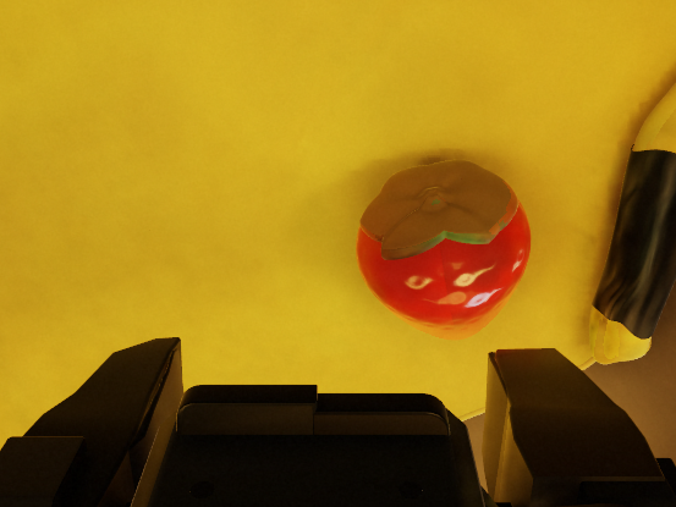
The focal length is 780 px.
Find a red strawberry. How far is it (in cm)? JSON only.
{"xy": [457, 219], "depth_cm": 17.0}
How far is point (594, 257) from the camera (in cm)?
20.9
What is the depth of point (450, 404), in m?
0.234
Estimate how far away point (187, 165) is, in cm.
20.2
